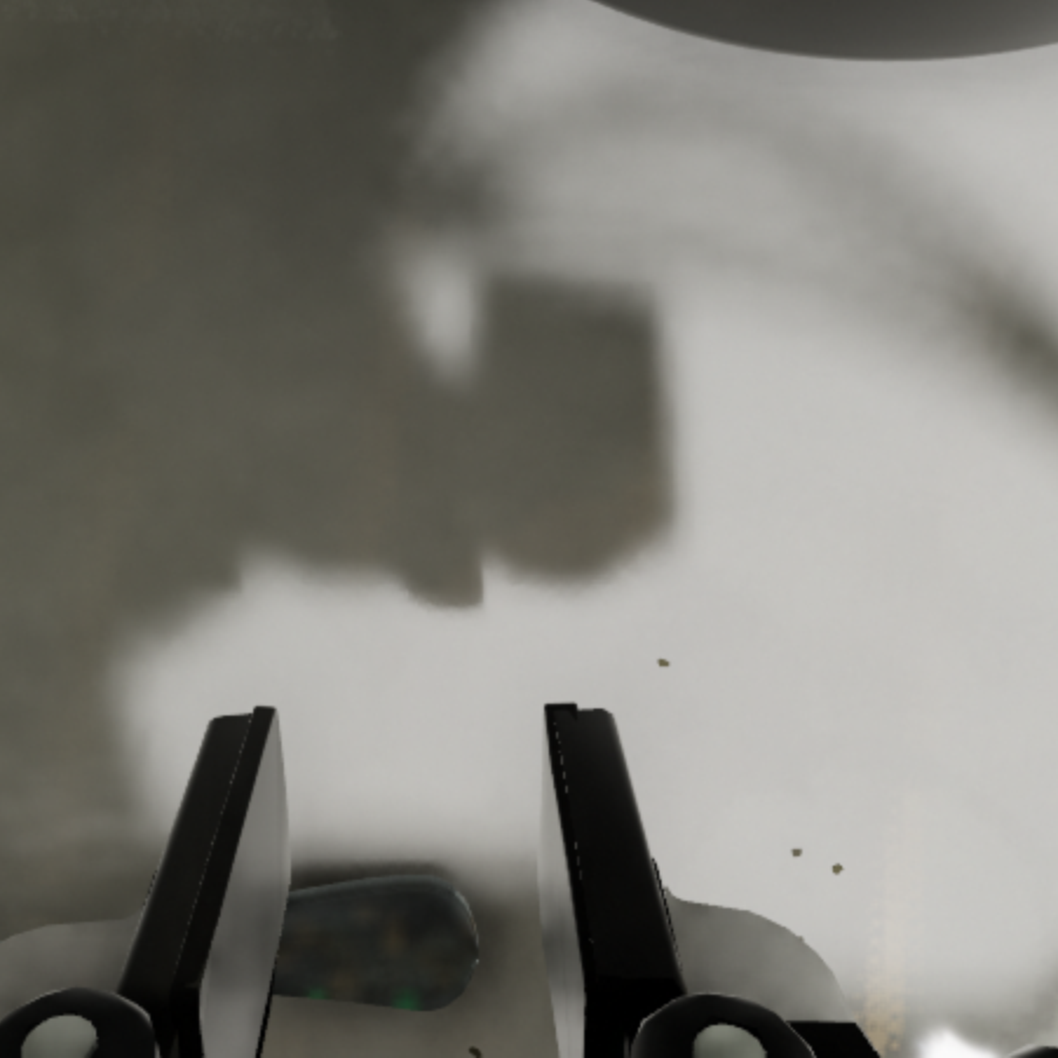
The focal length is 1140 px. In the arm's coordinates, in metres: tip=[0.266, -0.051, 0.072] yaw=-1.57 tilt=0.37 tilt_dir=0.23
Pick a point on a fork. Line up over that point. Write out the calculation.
Fork: at (348, 948)
Where the gripper would land: (449, 701)
Gap right in the image ≈ -0.014 m
Gap up in the image ≈ -0.034 m
Image right, in the arm's axes = (cos(yaw), sin(yaw)) = (cos(-1.57), sin(-1.57)) = (0.001, -1.000)
Image up, in the arm's axes = (-sin(yaw), cos(yaw)) = (1.000, 0.001)
Move = gap right × image right + gap up × image up = -0.014 × (0.001, -1.000) + (-0.034) × (1.000, 0.001) = (-0.034, 0.014) m
Goal = tip + move = (0.266, -0.051) + (-0.034, 0.014) = (0.232, -0.037) m
Length of the move = √((-0.034)² + 0.014²) = 0.037 m
Already lined up (within 0.02 m)? 0.037 ≥ 0.02, so no
